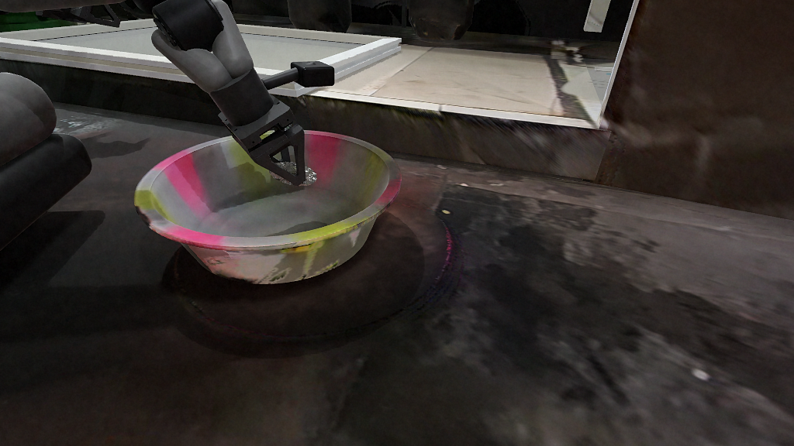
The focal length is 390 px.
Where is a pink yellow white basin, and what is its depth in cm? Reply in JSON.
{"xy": [202, 204], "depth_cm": 55.6}
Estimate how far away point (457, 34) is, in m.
1.490
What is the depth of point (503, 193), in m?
0.692
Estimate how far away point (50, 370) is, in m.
0.367
